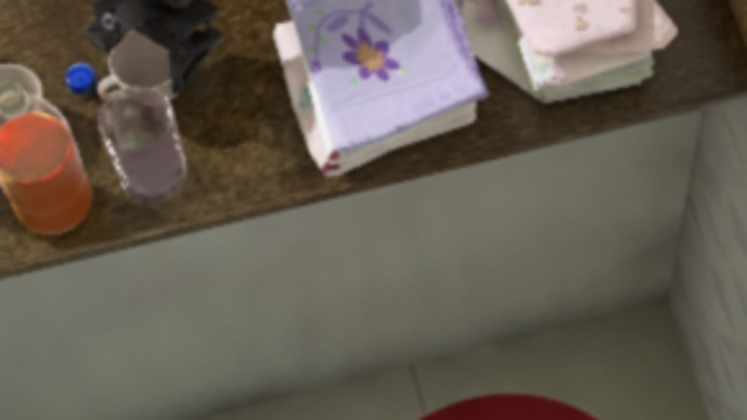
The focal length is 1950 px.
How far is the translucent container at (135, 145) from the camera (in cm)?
211.8
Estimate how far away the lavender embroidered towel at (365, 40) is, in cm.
202.2
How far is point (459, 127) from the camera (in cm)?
208.5
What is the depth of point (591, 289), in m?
2.888
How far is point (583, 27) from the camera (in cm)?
199.5
